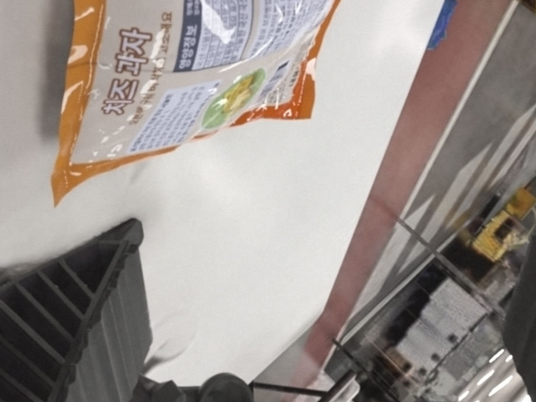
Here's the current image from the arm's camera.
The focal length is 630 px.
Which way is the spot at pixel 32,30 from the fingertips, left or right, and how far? 13.4 centimeters left
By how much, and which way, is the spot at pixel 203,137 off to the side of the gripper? 6.6 centimeters left
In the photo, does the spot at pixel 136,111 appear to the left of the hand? Yes
